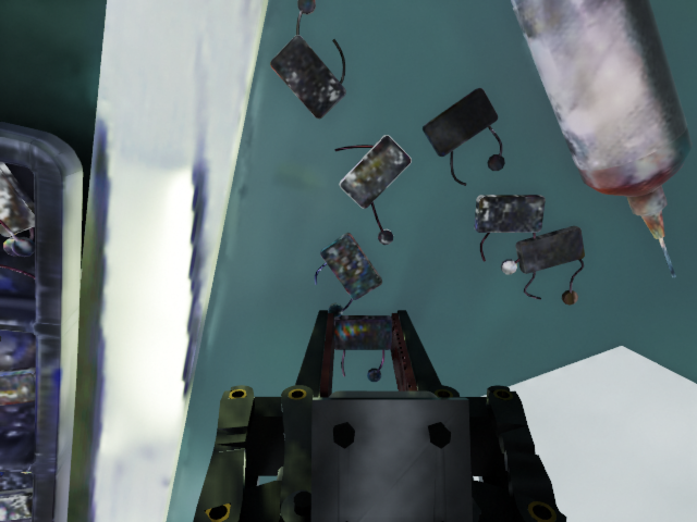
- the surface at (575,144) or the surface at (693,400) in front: The surface at (575,144)
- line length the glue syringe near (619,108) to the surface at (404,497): 6.0 in
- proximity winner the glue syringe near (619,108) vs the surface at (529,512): The surface at (529,512)
